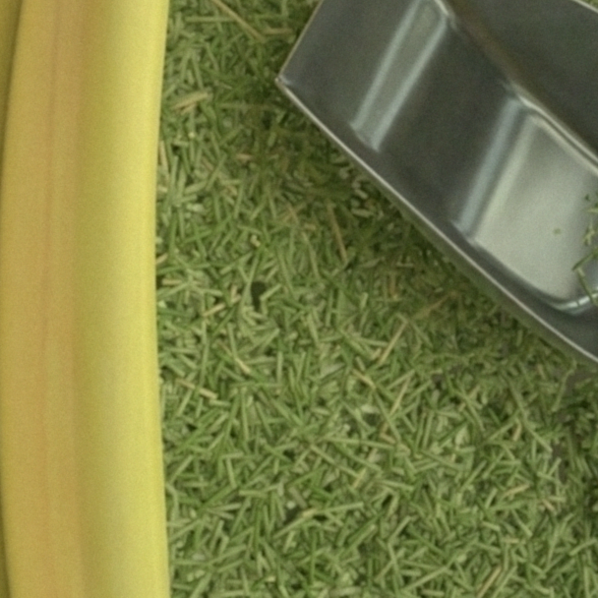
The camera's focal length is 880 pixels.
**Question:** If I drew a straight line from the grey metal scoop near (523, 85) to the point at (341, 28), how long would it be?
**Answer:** 2.6 inches

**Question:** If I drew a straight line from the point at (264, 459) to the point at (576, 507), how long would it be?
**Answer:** 3.7 inches

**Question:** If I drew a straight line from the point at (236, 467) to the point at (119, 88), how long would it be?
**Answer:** 6.2 inches

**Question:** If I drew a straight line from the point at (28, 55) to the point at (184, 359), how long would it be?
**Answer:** 4.2 inches

